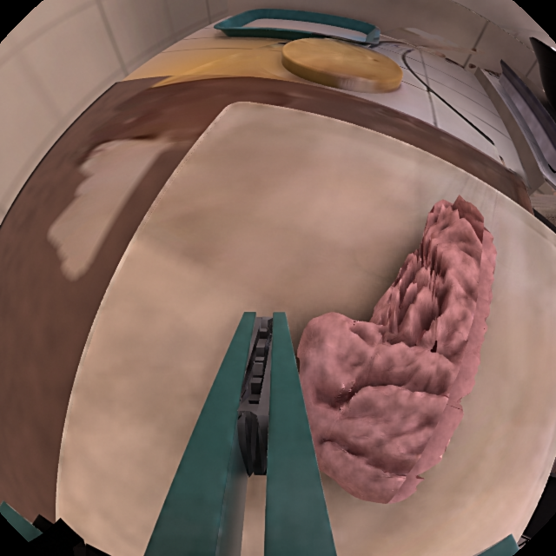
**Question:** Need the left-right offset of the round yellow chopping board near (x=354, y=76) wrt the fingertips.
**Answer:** 97 millimetres to the right.

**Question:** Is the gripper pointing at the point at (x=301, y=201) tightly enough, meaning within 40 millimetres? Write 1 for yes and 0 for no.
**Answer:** 0

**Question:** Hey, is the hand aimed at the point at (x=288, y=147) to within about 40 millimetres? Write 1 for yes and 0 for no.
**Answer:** 0

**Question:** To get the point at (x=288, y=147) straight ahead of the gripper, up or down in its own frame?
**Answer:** Up.

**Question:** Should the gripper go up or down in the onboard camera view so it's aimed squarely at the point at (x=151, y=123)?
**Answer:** Up.

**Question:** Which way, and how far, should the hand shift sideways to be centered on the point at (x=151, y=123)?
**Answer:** 133 millimetres to the left.

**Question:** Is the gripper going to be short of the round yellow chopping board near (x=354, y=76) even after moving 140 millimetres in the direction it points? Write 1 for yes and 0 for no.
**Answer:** 1

